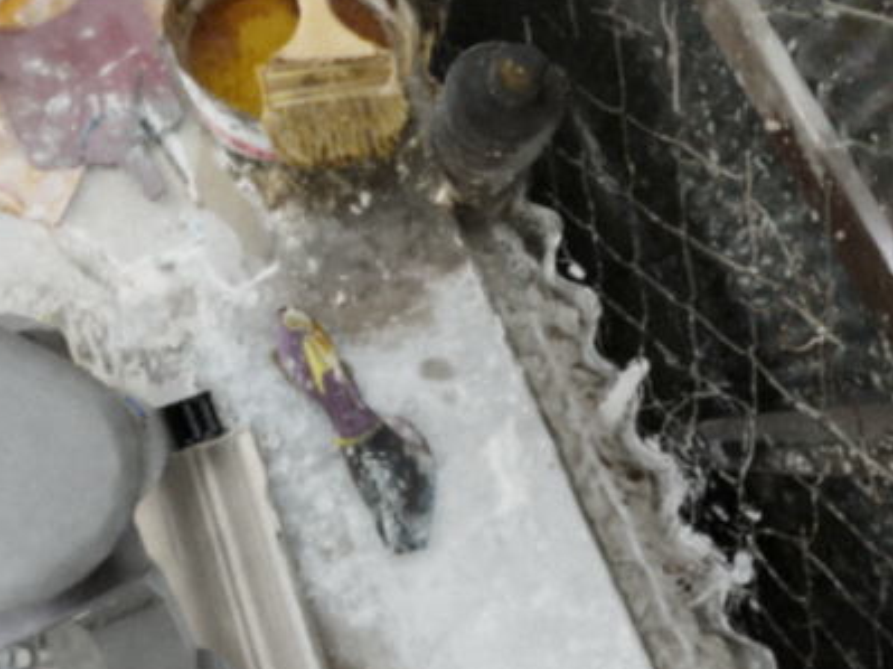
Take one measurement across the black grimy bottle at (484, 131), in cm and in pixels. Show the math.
Physical size ≈ 7.4 cm
Edge pixels: (436, 107), (536, 157)
Apparent size = √((536 - 436)² + (157 - 107)²) = 112 px
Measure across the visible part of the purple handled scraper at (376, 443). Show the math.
Physical size ≈ 16.7 cm
Edge pixels: (299, 306), (428, 536)
Apparent size = √((428 - 299)² + (536 - 306)²) = 264 px
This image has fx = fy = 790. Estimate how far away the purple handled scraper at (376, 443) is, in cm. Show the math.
Distance = focal length · physical size / apparent size = 790 · 16.7 / 264 = 50.0 cm
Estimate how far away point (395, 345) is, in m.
0.54
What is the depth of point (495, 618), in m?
0.50
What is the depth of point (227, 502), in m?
0.47
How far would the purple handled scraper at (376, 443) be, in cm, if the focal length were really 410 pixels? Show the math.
Distance = focal length · physical size / apparent size = 410 · 16.7 / 264 = 25.9 cm
